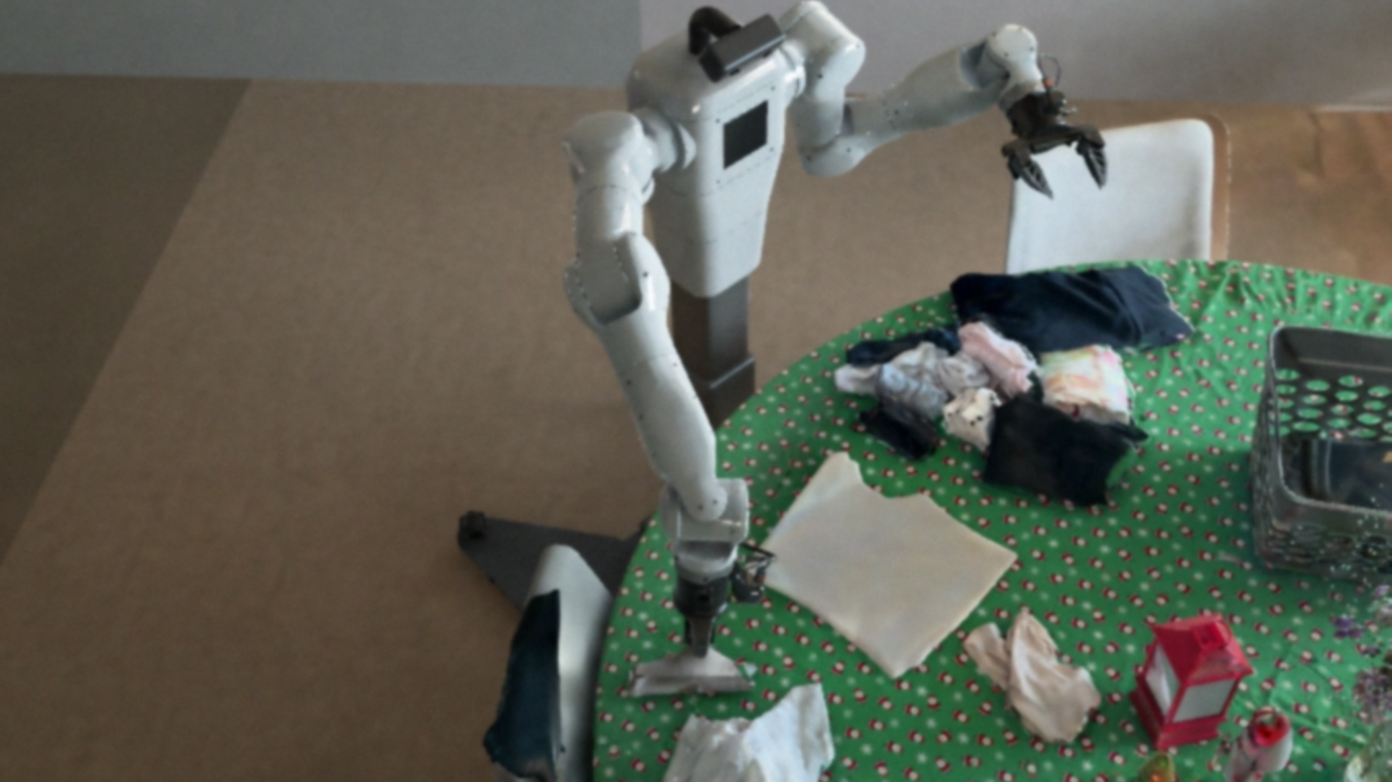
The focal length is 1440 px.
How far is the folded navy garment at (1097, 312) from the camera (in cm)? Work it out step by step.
Real span ≈ 33.6 cm
Endpoints: (959, 318), (1174, 309)
Span in pixels = √((1174 - 959)² + (318 - 309)²) = 215 px
Distance = focal length × real span / span in pixels = 1440 × 33.6 / 215 = 225.0 cm
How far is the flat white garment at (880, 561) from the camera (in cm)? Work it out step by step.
Real span ≈ 30.1 cm
Endpoints: (795, 499), (961, 621)
Span in pixels = √((961 - 795)² + (621 - 499)²) = 206 px
Distance = focal length × real span / span in pixels = 1440 × 30.1 / 206 = 210.4 cm
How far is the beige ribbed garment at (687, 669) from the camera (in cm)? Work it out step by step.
Real span ≈ 17.6 cm
Endpoints: (627, 672), (756, 666)
Span in pixels = √((756 - 627)² + (672 - 666)²) = 129 px
Distance = focal length × real span / span in pixels = 1440 × 17.6 / 129 = 196.5 cm
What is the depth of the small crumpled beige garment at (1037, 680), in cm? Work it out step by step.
Real span ≈ 18.4 cm
Endpoints: (983, 625), (1083, 728)
Span in pixels = √((1083 - 983)² + (728 - 625)²) = 144 px
Distance = focal length × real span / span in pixels = 1440 × 18.4 / 144 = 184.0 cm
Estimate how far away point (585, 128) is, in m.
2.02
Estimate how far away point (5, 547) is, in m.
3.22
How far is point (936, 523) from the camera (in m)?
2.10
